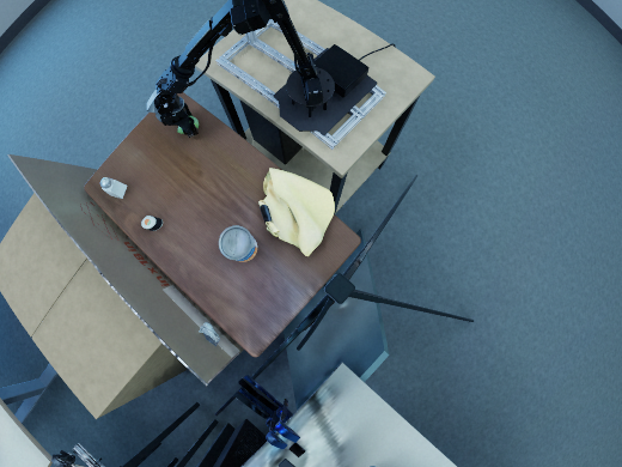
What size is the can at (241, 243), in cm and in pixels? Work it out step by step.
Real size: about 7.5 cm
Endpoints: (219, 243), (257, 243)
Size in pixels = 257 - 219 = 38 px
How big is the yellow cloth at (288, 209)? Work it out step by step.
Real size: about 14.4 cm
Endpoints: (265, 198), (327, 227)
Size in pixels = sqrt((327 - 265)^2 + (227 - 198)^2) = 68 px
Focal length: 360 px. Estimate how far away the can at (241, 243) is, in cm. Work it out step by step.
Distance from the camera = focal length * real size / size in pixels = 360 * 7.5 / 38 = 71.1 cm
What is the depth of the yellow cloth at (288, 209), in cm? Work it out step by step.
Distance from the camera = focal length * real size / size in pixels = 360 * 14.4 / 68 = 76.2 cm
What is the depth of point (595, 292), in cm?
127.4
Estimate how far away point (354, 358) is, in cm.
77.8
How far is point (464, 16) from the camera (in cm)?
144.4
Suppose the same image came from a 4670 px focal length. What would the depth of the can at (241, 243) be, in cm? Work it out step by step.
Distance from the camera = focal length * real size / size in pixels = 4670 * 7.5 / 38 = 921.7 cm
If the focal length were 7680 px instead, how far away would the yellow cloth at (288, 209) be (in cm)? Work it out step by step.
Distance from the camera = focal length * real size / size in pixels = 7680 * 14.4 / 68 = 1626.4 cm
